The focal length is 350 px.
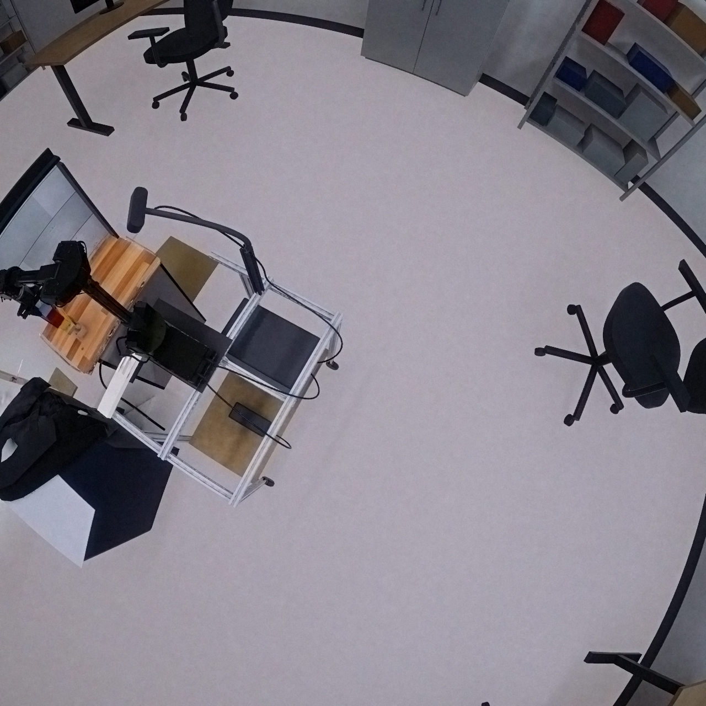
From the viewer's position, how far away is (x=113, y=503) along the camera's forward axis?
797mm

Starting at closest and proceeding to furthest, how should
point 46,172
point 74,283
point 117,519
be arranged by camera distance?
point 74,283
point 46,172
point 117,519

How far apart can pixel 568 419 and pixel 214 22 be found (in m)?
2.88

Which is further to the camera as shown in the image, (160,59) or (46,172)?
(160,59)

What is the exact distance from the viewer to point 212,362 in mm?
739

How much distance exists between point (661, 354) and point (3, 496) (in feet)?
7.16

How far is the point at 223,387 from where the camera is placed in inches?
45.29

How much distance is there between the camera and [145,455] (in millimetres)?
951

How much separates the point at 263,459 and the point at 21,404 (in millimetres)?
833

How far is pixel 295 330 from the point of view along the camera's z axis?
919 mm

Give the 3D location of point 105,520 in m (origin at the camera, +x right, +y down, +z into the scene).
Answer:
(-0.737, 0.498, 0.757)

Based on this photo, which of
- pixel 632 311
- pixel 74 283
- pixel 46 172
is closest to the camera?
pixel 74 283

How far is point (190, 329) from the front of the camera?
798 mm

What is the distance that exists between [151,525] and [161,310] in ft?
3.05

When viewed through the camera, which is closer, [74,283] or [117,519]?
[74,283]

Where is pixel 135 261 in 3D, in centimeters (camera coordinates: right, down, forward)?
(-63.9, -26.8, 85.2)

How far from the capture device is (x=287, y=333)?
3.000ft

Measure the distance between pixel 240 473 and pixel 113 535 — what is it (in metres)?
0.51

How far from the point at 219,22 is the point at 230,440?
2.18 m

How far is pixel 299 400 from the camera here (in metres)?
1.17

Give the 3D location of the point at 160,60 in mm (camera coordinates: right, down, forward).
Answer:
(-1122, -1705, 1278)

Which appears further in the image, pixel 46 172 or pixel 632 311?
pixel 632 311

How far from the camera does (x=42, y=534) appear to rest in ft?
2.12
